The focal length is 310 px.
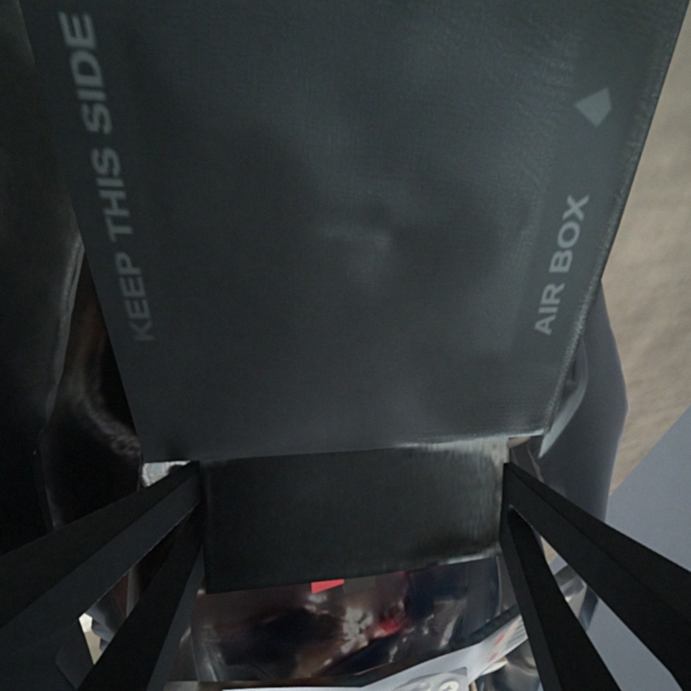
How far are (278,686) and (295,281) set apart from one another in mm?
172

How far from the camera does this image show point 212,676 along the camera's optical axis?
0.664 ft

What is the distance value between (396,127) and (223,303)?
49mm

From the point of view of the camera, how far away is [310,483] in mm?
85

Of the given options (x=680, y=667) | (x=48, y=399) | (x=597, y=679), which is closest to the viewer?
(x=680, y=667)

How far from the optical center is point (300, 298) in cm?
6.7

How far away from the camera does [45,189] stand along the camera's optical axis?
0.436 feet

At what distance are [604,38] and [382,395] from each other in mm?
85

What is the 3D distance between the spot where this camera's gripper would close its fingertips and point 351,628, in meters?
0.201

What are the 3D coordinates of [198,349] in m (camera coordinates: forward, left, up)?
(0.069, 0.033, -0.001)

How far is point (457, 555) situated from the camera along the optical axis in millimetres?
93

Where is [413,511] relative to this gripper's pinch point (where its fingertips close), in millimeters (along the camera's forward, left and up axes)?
(-16, -15, -8)

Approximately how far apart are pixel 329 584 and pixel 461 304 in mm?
199

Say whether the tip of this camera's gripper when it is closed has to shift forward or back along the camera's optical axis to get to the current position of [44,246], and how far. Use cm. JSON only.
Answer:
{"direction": "forward", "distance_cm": 3.0}

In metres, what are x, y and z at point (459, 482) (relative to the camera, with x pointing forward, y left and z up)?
(0.091, -0.034, -0.041)

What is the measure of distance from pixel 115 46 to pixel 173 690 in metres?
0.211

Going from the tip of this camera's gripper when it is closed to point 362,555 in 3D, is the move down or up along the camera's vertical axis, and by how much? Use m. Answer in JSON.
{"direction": "down", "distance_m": 0.020}

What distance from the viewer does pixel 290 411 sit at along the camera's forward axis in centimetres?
7.7

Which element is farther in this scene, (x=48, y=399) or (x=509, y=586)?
(x=509, y=586)

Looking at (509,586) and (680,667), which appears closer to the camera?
(680,667)

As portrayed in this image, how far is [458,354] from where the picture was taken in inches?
3.09

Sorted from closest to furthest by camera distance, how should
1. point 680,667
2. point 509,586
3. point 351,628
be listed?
point 680,667, point 509,586, point 351,628

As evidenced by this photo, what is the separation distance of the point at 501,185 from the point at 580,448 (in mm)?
204

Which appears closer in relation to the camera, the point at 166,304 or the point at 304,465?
the point at 166,304

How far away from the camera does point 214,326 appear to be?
0.220 feet

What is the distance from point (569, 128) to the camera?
0.063 metres

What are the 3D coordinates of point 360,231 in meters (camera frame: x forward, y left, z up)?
(0.064, -0.003, 0.024)
